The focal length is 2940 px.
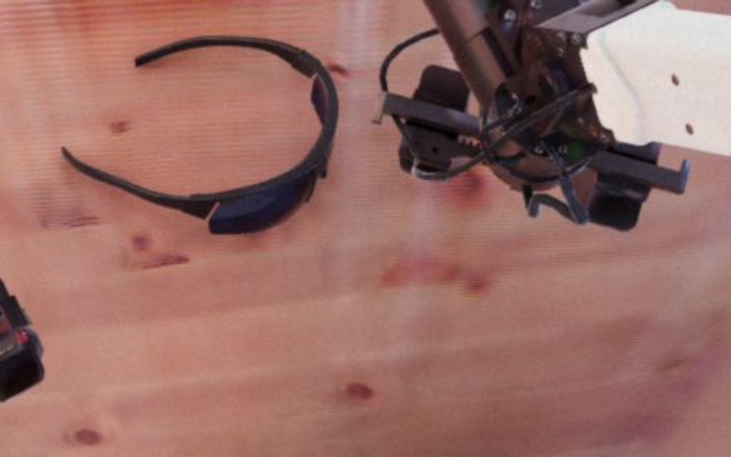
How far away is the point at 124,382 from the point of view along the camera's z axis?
5.555 ft

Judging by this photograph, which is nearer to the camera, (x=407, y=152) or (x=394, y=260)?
(x=407, y=152)

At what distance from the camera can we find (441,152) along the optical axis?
1572mm

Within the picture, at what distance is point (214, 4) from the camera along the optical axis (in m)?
1.90

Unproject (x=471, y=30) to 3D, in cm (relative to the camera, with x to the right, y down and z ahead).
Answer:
(5.3, -9.8, 146.2)

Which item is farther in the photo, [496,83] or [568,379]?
[568,379]

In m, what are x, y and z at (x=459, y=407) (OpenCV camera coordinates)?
(0.054, 0.103, 1.689)

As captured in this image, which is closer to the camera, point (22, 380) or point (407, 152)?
point (22, 380)

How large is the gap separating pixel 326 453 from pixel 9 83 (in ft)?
1.15

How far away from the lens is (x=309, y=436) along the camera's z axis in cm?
167.2

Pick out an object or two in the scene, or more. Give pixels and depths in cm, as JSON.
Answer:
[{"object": "sunglasses", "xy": [232, 214], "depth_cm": 174.2}]

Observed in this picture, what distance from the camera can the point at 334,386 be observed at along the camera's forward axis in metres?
1.70

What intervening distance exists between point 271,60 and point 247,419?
0.29m

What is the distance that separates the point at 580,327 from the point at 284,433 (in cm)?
19.1

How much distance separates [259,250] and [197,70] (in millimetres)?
155

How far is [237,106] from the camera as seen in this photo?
184.1 cm

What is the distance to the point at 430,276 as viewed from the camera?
175.4cm

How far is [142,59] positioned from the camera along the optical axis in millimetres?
1855
